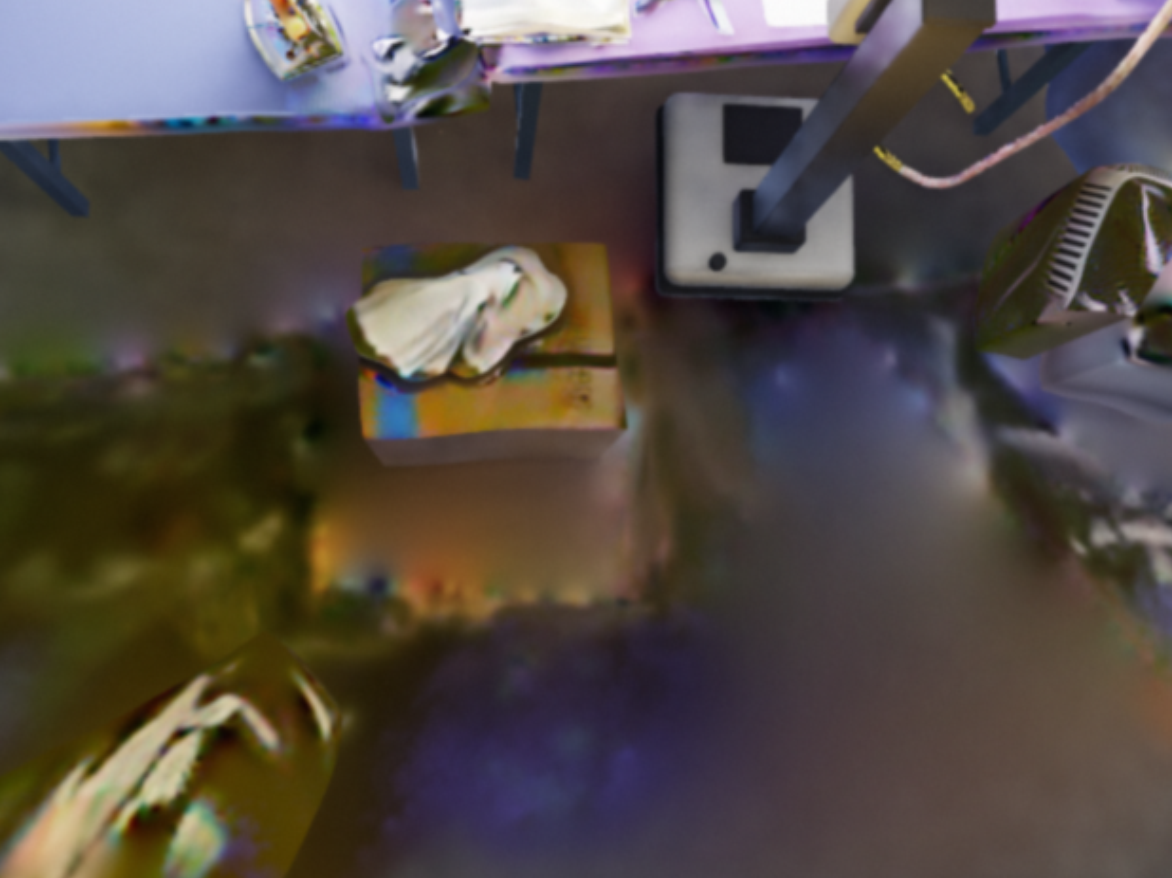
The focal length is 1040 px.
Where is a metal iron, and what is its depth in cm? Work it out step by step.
Pixel: (289, 35)
Edge pixels: (248, 25), (318, 0)
Size in pixels = √((318 − 248)² + (25 − 0)²) = 74 px
Real size ≈ 13.6 cm
Depth = focal length × real size ÷ size in pixels = 1040 × 13.6 ÷ 74 = 191.1 cm
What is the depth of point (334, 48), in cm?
191.4
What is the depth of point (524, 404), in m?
2.124
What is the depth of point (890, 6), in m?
1.635
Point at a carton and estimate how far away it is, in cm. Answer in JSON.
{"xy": [556, 410], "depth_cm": 212.6}
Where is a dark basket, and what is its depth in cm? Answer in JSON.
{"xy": [1089, 268], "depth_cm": 233.3}
